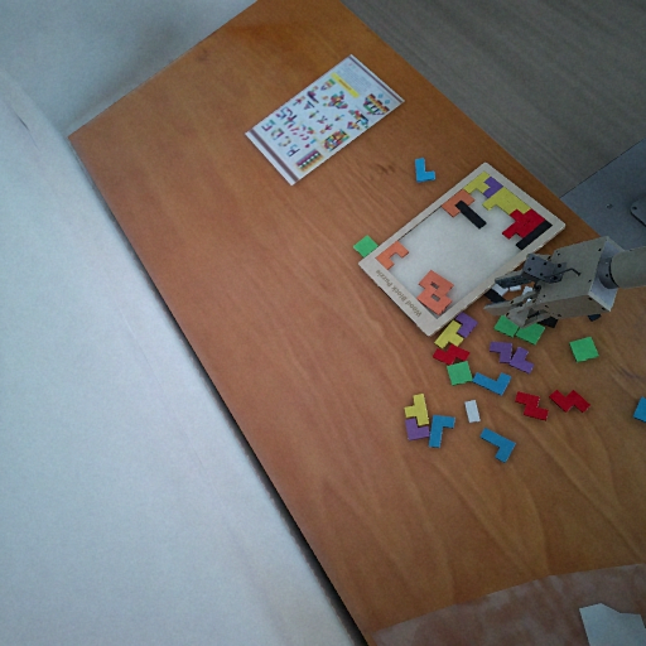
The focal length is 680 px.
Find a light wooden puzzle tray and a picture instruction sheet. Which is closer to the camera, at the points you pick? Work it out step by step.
Light wooden puzzle tray: pixel (463, 247), depth ~ 104.7 cm
Picture instruction sheet: pixel (322, 125), depth ~ 123.1 cm
Depths: 104.7 < 123.1
Closer to the camera: light wooden puzzle tray
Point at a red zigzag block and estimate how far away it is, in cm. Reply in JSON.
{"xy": [557, 399], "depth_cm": 91.4}
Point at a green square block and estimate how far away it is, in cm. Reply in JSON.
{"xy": [581, 352], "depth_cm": 93.1}
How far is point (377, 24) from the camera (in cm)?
233.4
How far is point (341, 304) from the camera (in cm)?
106.9
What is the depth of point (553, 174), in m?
1.905
